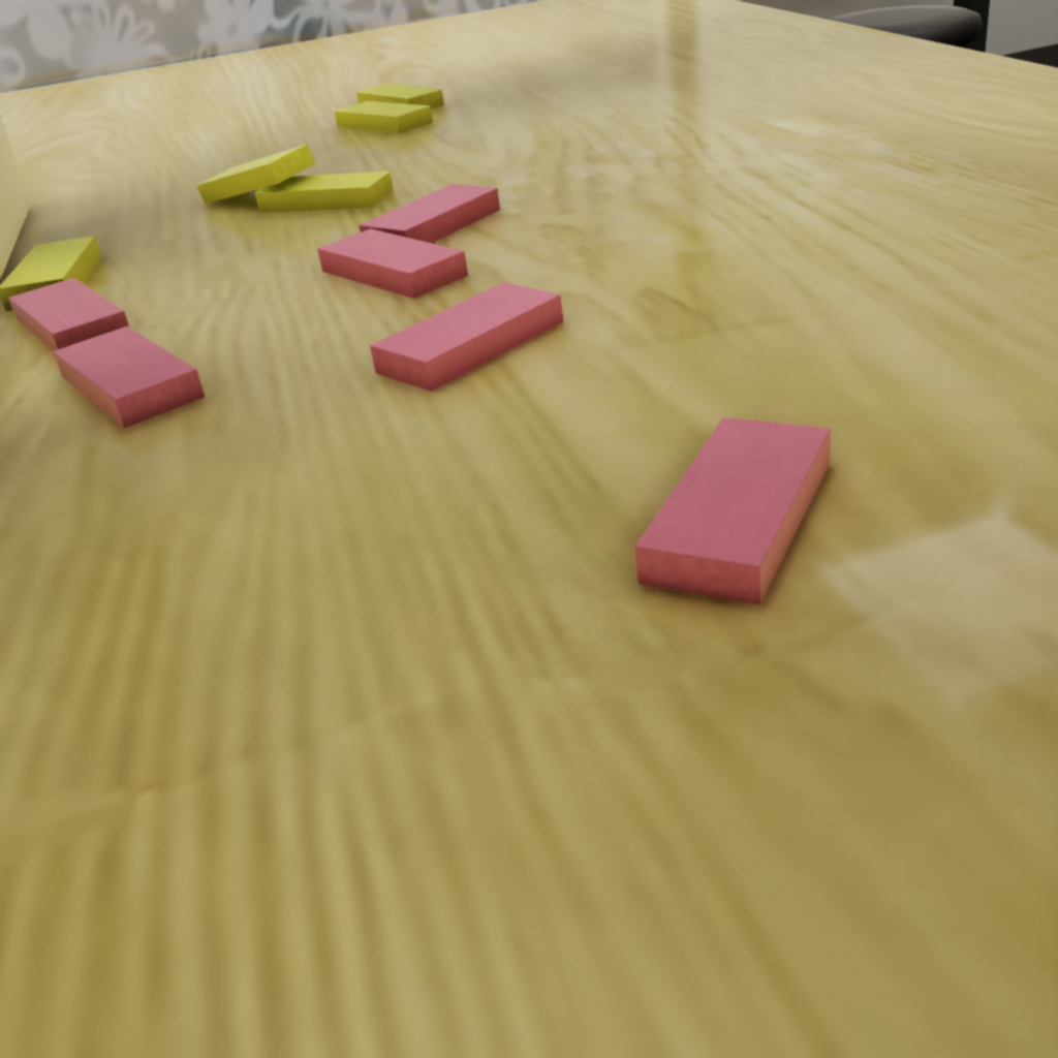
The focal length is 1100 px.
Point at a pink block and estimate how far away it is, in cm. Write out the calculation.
Position in the image: (728, 485)
Edge pixels: (680, 479), (794, 535)
Apparent size = sqrt((794 - 680)^2 + (535 - 479)^2) = 127 px
Physical size ≈ 2.1 cm
Distance from the camera = focal length * physical size / apparent size = 1100 * 2.1 / 127 = 18.2 cm
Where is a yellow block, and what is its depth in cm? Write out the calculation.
Position in the image: (274, 199)
Edge pixels: (255, 196), (393, 188)
Apparent size = sqrt((393 - 255)^2 + (196 - 188)^2) = 138 px
Physical size ≈ 4.9 cm
Distance from the camera = focal length * physical size / apparent size = 1100 * 4.9 / 138 = 39.1 cm
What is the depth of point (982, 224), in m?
0.297
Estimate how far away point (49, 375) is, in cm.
28.7
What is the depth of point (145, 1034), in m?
0.118
